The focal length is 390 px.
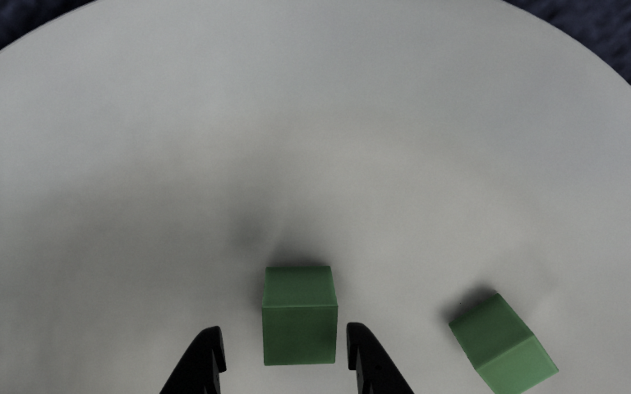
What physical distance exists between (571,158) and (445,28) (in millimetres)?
51

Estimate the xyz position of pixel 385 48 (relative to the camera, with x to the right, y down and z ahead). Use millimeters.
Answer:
(16, -33, 86)

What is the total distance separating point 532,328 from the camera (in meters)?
0.138

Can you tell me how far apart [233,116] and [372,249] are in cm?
5.7

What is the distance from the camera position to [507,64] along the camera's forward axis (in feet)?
0.285

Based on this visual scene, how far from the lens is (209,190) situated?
0.355 ft

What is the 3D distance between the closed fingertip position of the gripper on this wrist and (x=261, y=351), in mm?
34

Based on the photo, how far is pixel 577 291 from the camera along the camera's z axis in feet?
0.418

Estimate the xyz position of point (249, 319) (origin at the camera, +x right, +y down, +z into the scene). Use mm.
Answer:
(-22, 40, 125)

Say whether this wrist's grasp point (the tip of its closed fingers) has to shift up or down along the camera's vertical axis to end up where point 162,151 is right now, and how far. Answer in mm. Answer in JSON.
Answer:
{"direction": "up", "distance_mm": 47}

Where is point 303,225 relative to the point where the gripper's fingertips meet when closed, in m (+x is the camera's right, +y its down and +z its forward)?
(0.000, -0.027, 0.009)

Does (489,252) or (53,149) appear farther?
(489,252)

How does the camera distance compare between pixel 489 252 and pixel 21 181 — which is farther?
pixel 489 252

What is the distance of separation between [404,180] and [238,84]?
53 millimetres

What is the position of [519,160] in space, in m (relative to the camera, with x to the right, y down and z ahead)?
(0.056, -0.010, 0.105)

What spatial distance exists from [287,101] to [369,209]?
4.0 centimetres

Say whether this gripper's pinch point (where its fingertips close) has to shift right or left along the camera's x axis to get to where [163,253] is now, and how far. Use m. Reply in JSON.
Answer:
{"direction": "left", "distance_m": 0.041}

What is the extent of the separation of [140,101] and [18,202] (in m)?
0.043

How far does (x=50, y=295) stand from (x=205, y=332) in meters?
0.056

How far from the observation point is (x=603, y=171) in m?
0.102

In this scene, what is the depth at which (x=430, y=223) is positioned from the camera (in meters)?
0.117

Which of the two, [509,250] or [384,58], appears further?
[509,250]

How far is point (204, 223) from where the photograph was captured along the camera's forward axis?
11.2 centimetres

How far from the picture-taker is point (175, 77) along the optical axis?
0.285ft

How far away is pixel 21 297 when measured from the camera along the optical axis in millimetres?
115
